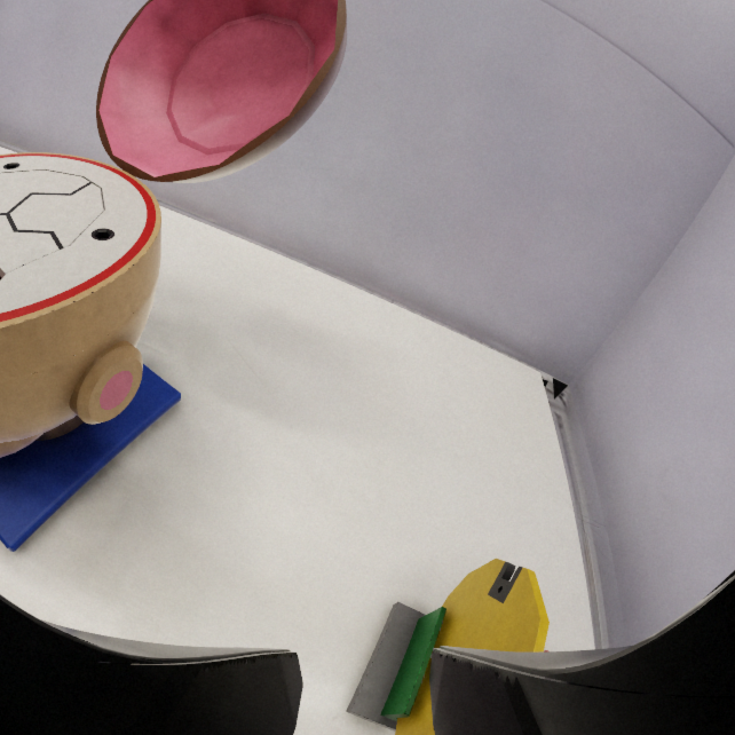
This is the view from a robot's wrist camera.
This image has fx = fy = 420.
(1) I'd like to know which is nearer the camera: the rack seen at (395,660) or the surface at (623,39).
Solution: Looks like the rack seen at (395,660).
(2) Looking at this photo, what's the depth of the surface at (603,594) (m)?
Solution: Roughly 0.312 m.
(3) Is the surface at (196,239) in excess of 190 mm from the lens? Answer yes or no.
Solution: yes
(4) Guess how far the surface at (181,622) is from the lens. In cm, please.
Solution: It's roughly 18.8 cm from the lens.
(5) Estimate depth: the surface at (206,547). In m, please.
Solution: Depth: 0.227 m.
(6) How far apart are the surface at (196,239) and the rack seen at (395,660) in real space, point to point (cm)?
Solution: Around 47.1 cm.
